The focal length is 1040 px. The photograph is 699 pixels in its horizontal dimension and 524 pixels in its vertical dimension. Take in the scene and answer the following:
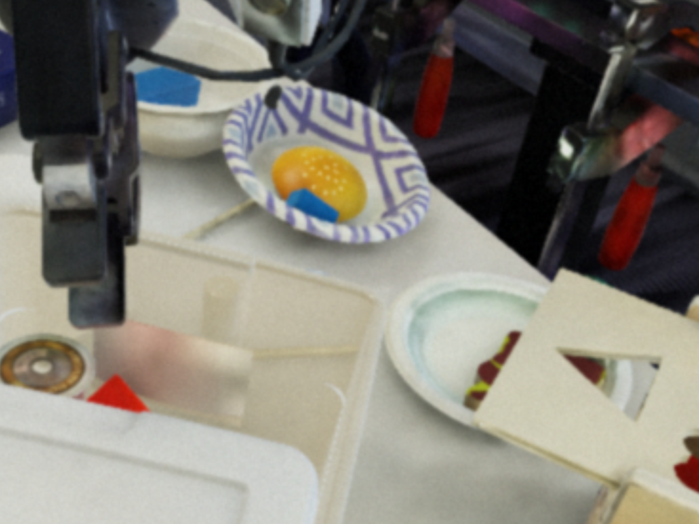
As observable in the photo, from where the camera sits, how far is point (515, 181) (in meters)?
0.890

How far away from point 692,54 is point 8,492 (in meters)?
0.528

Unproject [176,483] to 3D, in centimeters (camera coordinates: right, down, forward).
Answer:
(-6.1, 7.7, 35.7)

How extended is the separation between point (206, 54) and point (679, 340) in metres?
0.491

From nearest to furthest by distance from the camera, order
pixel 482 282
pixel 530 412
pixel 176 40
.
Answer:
pixel 530 412 < pixel 482 282 < pixel 176 40

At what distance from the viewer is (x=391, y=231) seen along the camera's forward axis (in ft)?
2.262

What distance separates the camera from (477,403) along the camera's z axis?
590mm

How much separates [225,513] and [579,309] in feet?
0.677

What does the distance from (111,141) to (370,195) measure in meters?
0.398

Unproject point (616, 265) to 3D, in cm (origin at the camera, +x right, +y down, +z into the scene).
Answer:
(20.1, 0.3, 79.5)

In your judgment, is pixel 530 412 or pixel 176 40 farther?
pixel 176 40

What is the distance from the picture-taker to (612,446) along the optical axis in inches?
16.05

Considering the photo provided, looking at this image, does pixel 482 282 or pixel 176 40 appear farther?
pixel 176 40

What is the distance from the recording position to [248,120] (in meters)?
0.724

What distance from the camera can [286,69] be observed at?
0.551 metres

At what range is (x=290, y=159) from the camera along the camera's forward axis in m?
0.733

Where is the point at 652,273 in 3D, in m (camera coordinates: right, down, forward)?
(0.617, 0.025, 2.149)

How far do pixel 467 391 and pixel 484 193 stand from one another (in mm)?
1732

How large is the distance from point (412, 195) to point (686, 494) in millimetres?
384

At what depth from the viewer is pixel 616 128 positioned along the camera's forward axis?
2.291ft

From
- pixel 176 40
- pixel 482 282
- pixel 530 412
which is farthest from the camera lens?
pixel 176 40

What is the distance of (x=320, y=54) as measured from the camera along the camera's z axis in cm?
57.2
